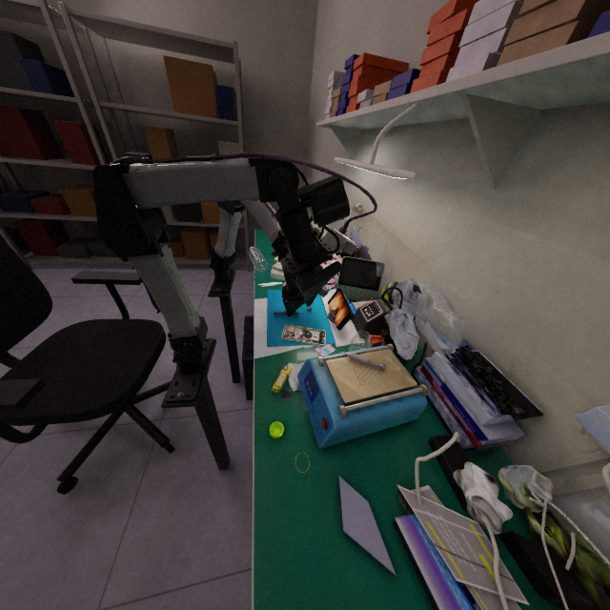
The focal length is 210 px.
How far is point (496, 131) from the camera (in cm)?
42.0
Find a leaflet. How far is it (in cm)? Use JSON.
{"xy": [467, 567], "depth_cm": 32.1}
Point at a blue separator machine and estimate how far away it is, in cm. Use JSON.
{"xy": [354, 410], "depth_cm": 44.2}
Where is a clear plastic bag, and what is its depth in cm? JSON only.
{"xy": [437, 315], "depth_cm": 53.1}
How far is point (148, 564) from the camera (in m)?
0.76
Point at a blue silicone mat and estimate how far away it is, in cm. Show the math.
Position in the image: (319, 323)
Edge pixels: (266, 318), (327, 318)
Size in the image = 327 − 266 = 61 px
True size ≈ 22.7 cm
Depth = focal length × true size / size in the image = 210 × 22.7 / 61 = 78.1 cm
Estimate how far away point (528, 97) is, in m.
0.36
